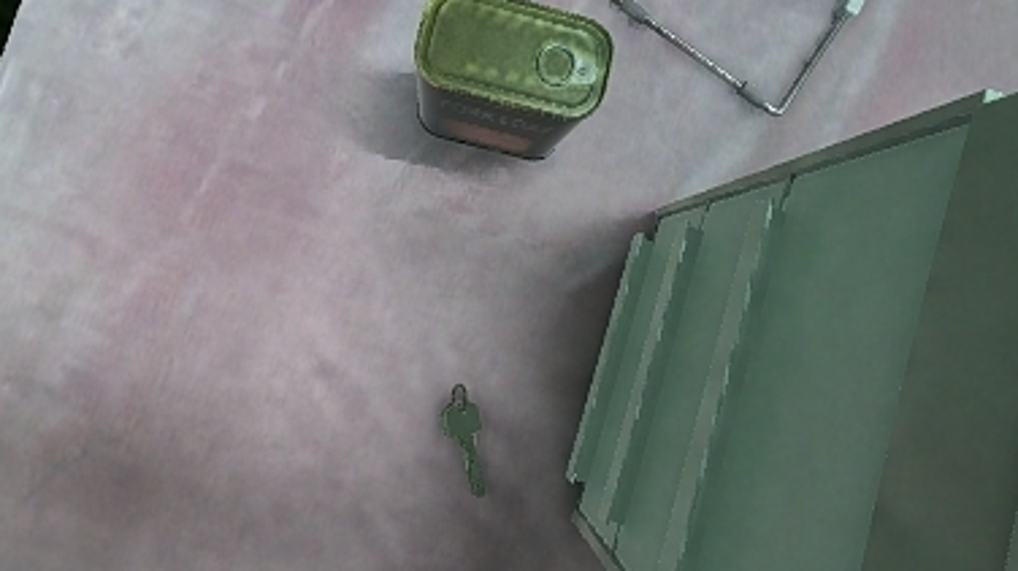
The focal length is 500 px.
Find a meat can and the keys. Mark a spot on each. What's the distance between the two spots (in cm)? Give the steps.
Meat can: at (480, 69), depth ~ 24.8 cm
Keys: at (464, 418), depth ~ 30.7 cm
Gap across the image ~ 19.1 cm
Depth gap = 30.7 - 24.8 = 5.9 cm
Distance = sqrt(gap across the image**2 + depth gap**2) = sqrt(19.1**2 + 5.9**2) = 20.0 cm
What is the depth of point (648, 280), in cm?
32.1
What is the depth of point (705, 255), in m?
0.26
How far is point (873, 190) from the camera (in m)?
0.17
